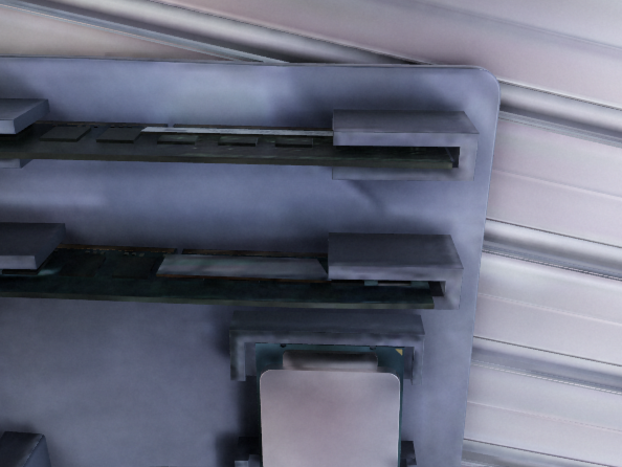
Input: How far is the silver processor chip @ (350, 413) from where the picture was taken (millimeters)? Return JSON.
Output: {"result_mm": 213}
Input: Depth check: which is nearer the camera, the spot at pixel (256, 217) or the spot at pixel (65, 152)? Return JSON.
Output: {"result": "spot at pixel (65, 152)"}
Input: Give an estimate of the distance between the spot at pixel (583, 299) and the spot at pixel (160, 416). [millimeters] Return JSON.
Output: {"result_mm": 142}
Input: Tell me the depth offset from the spot at pixel (473, 28) to the spot at pixel (516, 369). [millimeters] Return JSON.
Output: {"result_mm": 41}
Input: Is the separation between the spot at pixel (160, 307) and the camera under 92 millimeters? Return JSON.
Output: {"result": false}
Input: Find the depth of the spot at pixel (583, 299). [millimeters] Return JSON.
Output: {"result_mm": 218}
Input: If you measured straight from the spot at pixel (516, 369) to the silver processor chip @ (350, 413) with a ruler, what would you get (millimeters)? Return JSON.
Output: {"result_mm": 59}
